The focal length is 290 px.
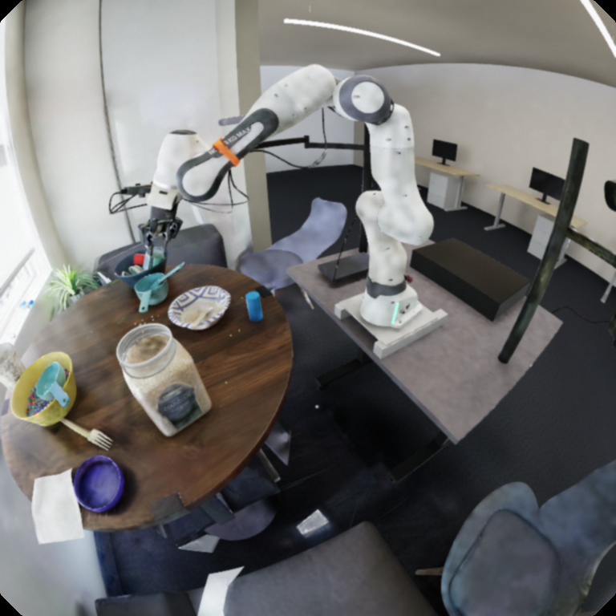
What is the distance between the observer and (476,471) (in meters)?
1.226

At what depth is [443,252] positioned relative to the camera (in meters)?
1.225

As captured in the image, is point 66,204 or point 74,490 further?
point 66,204

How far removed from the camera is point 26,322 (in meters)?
0.964

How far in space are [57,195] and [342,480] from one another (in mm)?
2561

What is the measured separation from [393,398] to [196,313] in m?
1.414

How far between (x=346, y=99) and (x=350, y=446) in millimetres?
1523

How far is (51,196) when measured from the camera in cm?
136.8

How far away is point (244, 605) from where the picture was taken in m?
0.565

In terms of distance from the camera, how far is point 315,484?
1.268 meters

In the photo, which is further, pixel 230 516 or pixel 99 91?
pixel 99 91

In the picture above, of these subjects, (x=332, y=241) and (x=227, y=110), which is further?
(x=332, y=241)

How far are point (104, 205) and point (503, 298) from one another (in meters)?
2.414

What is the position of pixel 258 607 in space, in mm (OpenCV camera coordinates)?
(-159, 968, 565)

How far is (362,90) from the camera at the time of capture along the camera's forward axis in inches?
17.66

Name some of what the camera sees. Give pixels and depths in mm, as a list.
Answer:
- purple lid (98,487): 304 mm
- blue cylinder block (254,311): 602 mm
- white paper (64,508): 258 mm
- patterned white bowl (185,309): 648 mm

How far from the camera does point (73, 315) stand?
654 millimetres

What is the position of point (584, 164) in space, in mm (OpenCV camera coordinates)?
(642, -334, 391)
